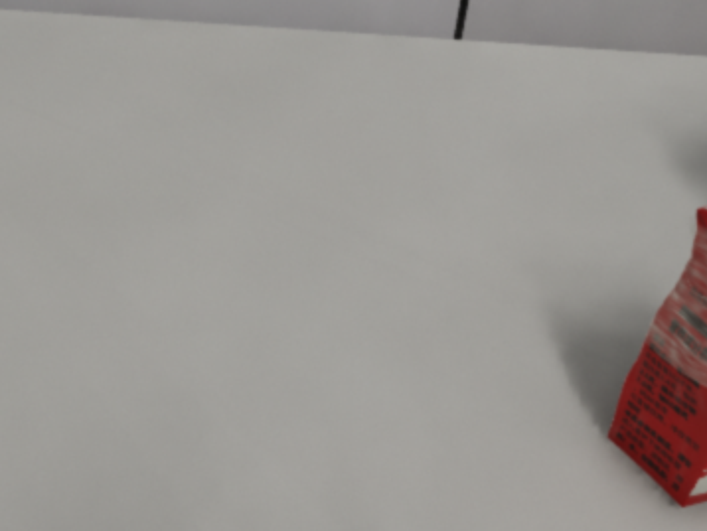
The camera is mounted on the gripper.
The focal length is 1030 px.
Of pixel (182, 176) and pixel (115, 439), the shallower in depth is pixel (115, 439).
Relative to the camera, pixel (26, 425) sits at a depth of twelve inches.
Measured from the camera, pixel (249, 354) is fourteen inches away.
Looking through the camera, pixel (66, 210) is about sixteen inches away.
Pixel (66, 210) and pixel (26, 425) are five inches apart.
Pixel (182, 176) and pixel (249, 354) sit about five inches from each other.
